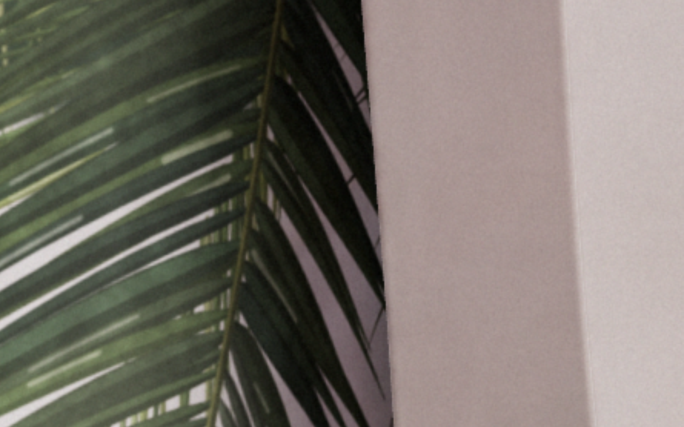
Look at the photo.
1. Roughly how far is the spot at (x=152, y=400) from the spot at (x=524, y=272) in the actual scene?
Approx. 0.060 m.
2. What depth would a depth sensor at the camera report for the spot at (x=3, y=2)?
Approx. 0.239 m.
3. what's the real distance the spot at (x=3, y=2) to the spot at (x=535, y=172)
Approx. 0.076 m.
